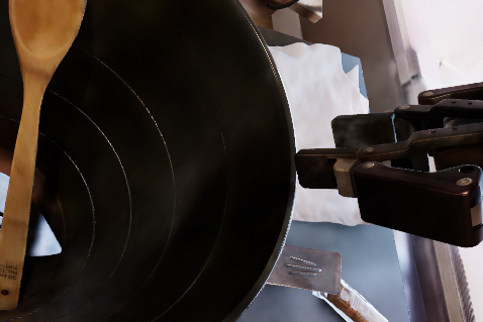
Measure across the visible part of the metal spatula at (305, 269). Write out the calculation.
Actual size ≈ 5.2 cm
Endpoints: (303, 289), (309, 248)
Size in the image = √((309 - 303)² + (289 - 248)²) = 41 px
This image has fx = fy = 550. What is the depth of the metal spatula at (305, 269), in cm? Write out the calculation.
Depth = focal length × actual size / size in the image = 550 × 5.2 / 41 = 69.8 cm
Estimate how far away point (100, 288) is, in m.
0.427
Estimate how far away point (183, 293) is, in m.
0.345
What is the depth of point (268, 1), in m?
0.876
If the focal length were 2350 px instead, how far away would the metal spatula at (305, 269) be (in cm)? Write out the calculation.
Depth = focal length × actual size / size in the image = 2350 × 5.2 / 41 = 298.0 cm
